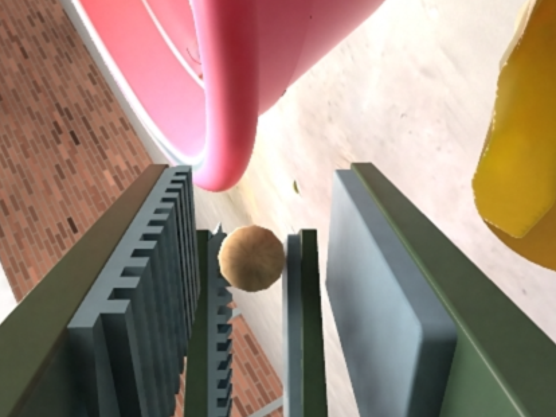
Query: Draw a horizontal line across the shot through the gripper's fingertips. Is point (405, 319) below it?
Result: Yes.
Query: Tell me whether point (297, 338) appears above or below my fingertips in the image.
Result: In the image, point (297, 338) is below the fingertips.
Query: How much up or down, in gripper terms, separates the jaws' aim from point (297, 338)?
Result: About 0.028 m down.
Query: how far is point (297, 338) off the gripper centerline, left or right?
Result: Roughly 0.009 m to the right.
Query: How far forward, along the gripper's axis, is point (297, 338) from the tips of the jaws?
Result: Approx. 0.007 m.
